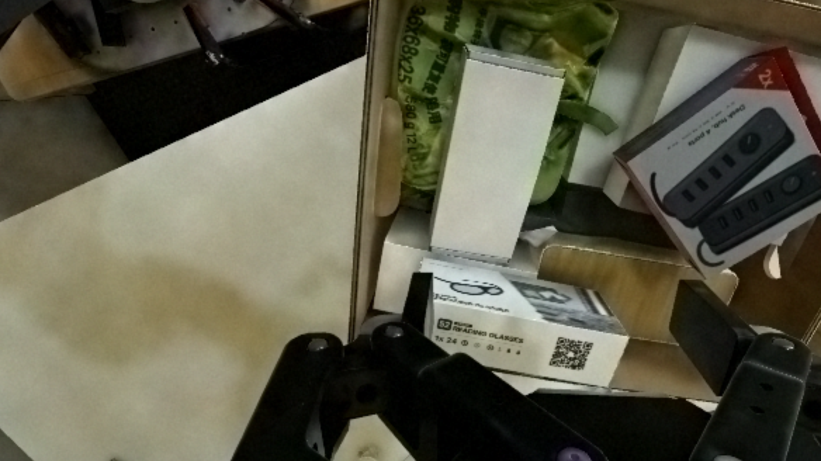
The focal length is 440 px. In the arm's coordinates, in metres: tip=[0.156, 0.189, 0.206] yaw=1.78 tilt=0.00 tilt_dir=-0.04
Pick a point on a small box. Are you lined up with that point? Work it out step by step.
Small box: pixel (488, 167)
Going straight down, the gripper lands at: (507, 168)
Offset right in the image ≈ -0.015 m
Offset up in the image ≈ 0.000 m
Image right, in the arm's axes = (cos(yaw), sin(yaw)) = (cos(1.78), sin(1.78)) = (-0.208, 0.978)
Image up, in the arm's axes = (-sin(yaw), cos(yaw)) = (-0.978, -0.208)
Move = offset right · image right + offset up · image up = -0.015 · (-0.208, 0.978) + 0.000 · (-0.978, -0.208) = (0.003, -0.015) m
New position = tip + move = (0.156, 0.189) + (0.003, -0.015) = (0.159, 0.174) m
Length of the move = √(0.003² + (-0.015)²) = 0.015 m
Lined up (within 0.02 m)? 0.015 < 0.02, so yes
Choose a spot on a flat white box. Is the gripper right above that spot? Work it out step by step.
Flat white box: pixel (699, 52)
Going straight down, the gripper lands at: (507, 168)
Offset right in the image ≈ 0.138 m
Offset up in the image ≈ 0.088 m
Image right, in the arm's axes = (cos(yaw), sin(yaw)) = (cos(1.78), sin(1.78)) = (-0.208, 0.978)
Image up, in the arm's axes = (-sin(yaw), cos(yaw)) = (-0.978, -0.208)
Move = offset right · image right + offset up · image up = 0.138 · (-0.208, 0.978) + 0.088 · (-0.978, -0.208) = (-0.115, 0.117) m
New position = tip + move = (0.156, 0.189) + (-0.115, 0.117) = (0.041, 0.306) m
Length of the move = √((-0.115)² + 0.117²) = 0.164 m
Lined up (within 0.02 m)? 0.164 ≥ 0.02, so no
